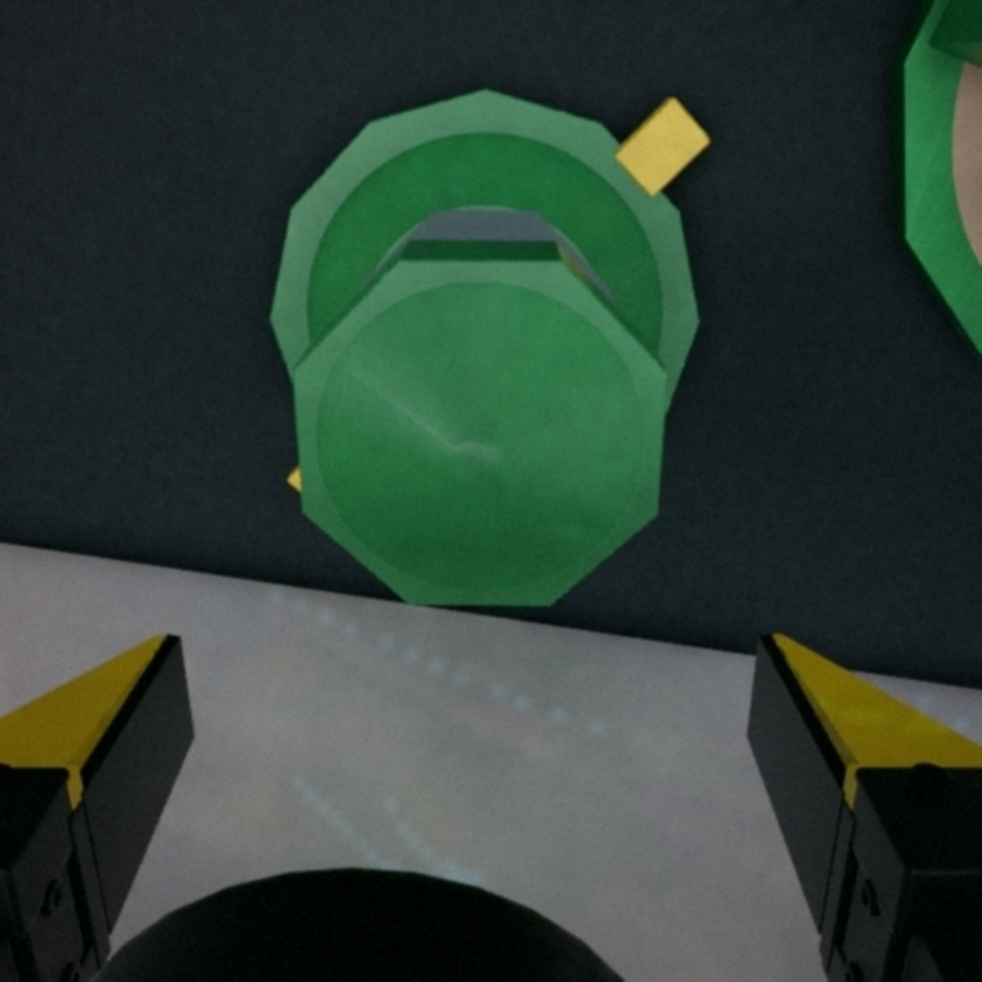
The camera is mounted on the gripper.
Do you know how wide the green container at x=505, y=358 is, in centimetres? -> 10.6 centimetres or so.
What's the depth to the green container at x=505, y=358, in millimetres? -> Estimated at 157 millimetres.
